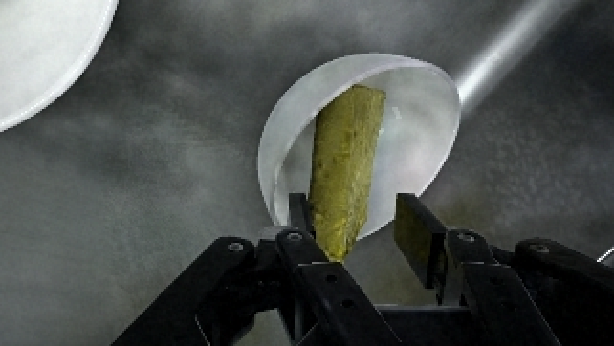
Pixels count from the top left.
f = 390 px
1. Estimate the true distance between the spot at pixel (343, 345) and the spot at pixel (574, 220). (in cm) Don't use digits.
twenty centimetres
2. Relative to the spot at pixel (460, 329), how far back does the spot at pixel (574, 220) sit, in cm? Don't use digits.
fourteen centimetres
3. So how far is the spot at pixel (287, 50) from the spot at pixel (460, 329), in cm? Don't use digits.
fifteen centimetres
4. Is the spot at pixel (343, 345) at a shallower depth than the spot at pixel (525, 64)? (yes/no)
yes
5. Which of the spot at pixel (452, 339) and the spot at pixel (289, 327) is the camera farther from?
the spot at pixel (289, 327)
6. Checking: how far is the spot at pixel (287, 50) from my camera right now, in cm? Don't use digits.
twenty centimetres
